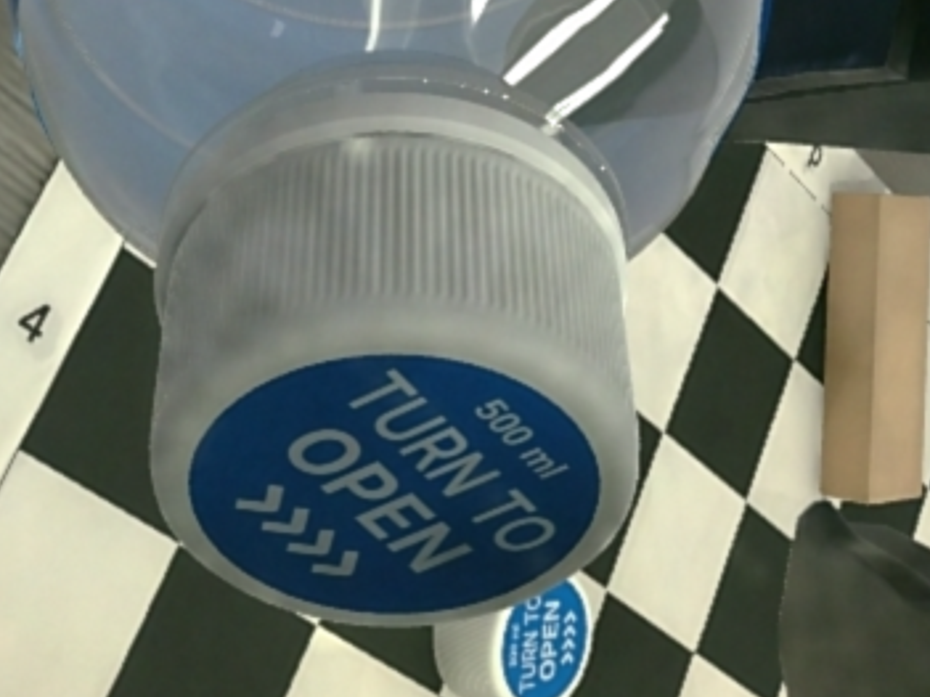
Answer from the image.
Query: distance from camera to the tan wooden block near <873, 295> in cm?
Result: 42.2 centimeters
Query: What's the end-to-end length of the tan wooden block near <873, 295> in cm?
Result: 7.4 centimeters
